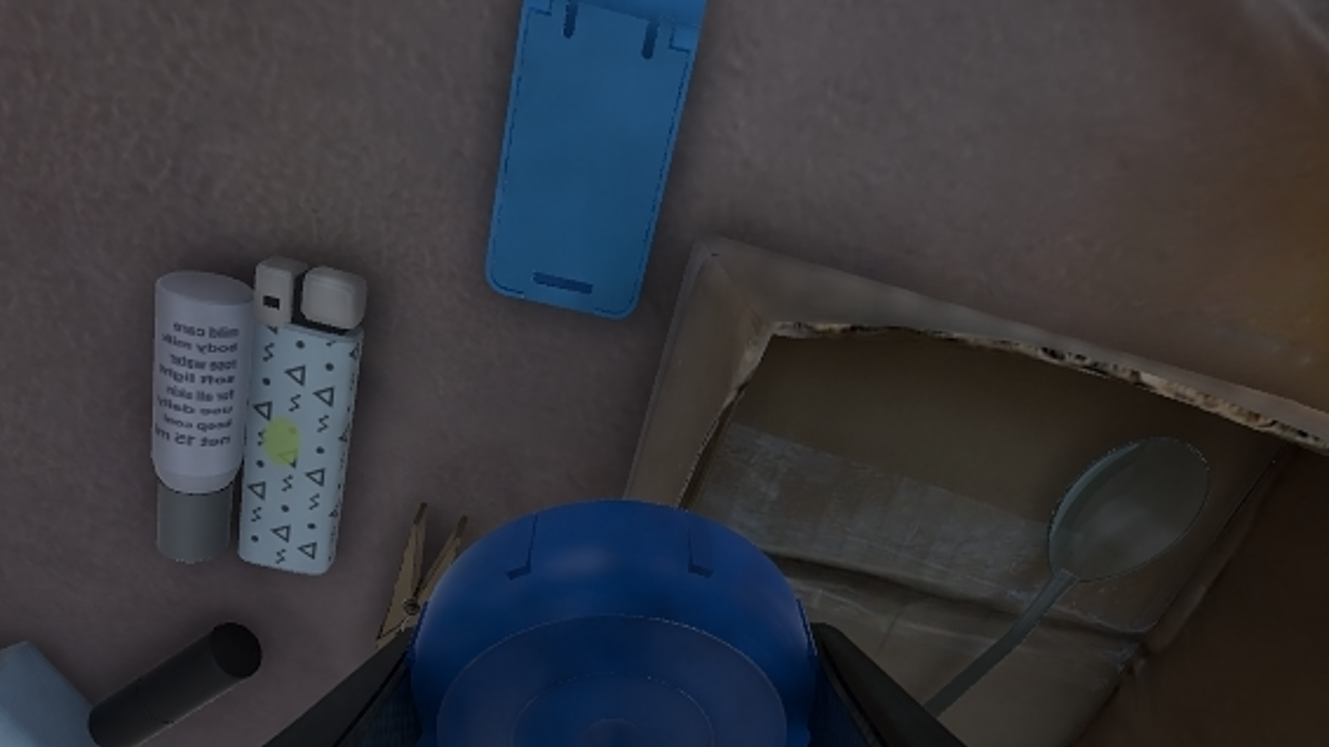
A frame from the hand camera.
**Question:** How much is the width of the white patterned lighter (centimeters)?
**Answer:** 2.4 centimeters

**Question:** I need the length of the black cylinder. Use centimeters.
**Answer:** 5.4 centimeters

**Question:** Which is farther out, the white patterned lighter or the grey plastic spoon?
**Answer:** the grey plastic spoon

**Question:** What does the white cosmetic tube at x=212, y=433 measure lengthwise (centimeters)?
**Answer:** 5.3 centimeters

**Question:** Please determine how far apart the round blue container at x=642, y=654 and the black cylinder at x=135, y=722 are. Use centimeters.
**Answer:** 20.6 centimeters

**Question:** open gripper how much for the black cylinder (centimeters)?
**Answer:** 1.7 centimeters

